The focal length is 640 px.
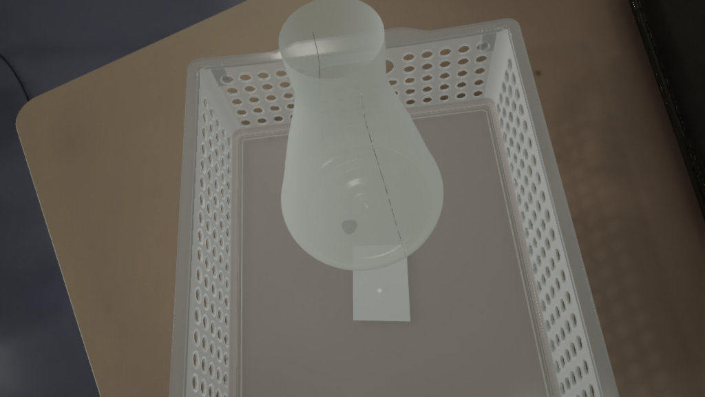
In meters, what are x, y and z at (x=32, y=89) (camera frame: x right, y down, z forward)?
(-0.856, -0.290, 1.722)

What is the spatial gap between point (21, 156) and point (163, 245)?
138.1 centimetres

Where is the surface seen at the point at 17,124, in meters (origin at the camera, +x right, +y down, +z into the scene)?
(-0.263, -0.058, 0.504)

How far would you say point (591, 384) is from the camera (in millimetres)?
310

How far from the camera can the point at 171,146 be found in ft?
1.571

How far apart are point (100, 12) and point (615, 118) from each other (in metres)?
1.718

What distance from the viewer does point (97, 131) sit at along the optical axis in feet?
1.616

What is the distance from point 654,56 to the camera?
0.437m

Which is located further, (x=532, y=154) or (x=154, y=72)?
(x=154, y=72)

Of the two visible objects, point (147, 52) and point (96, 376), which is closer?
point (96, 376)

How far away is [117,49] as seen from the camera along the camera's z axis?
1759mm

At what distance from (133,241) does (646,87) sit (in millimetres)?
378

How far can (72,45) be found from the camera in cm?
178.2

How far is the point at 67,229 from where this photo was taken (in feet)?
1.492

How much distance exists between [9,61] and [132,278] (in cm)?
162.5

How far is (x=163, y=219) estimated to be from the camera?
0.450 metres

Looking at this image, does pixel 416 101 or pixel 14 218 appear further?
pixel 14 218
